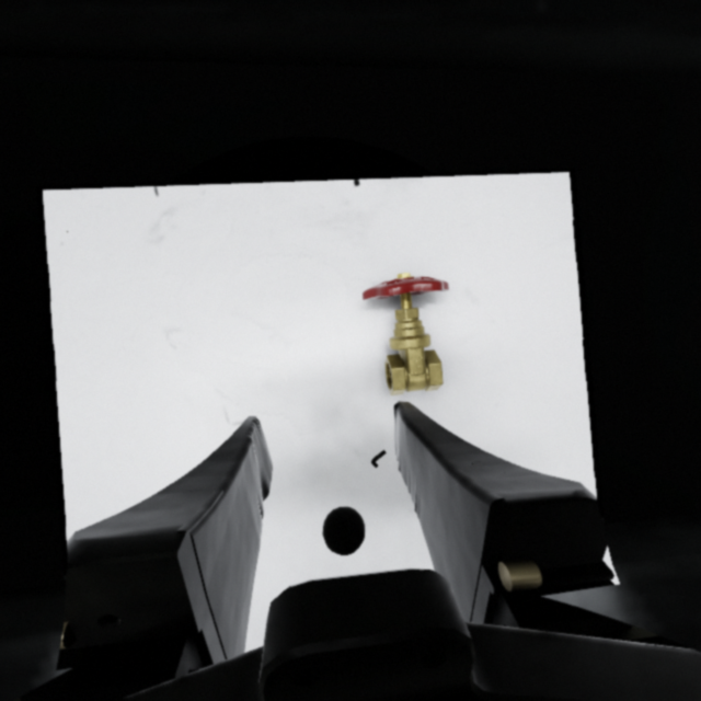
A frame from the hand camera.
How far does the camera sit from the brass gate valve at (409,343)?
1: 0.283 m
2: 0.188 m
2

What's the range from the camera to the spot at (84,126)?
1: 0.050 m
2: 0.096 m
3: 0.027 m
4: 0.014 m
4

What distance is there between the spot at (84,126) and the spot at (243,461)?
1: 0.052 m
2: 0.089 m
2

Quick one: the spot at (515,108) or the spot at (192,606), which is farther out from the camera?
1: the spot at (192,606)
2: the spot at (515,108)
1

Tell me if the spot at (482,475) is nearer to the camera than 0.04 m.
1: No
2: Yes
1

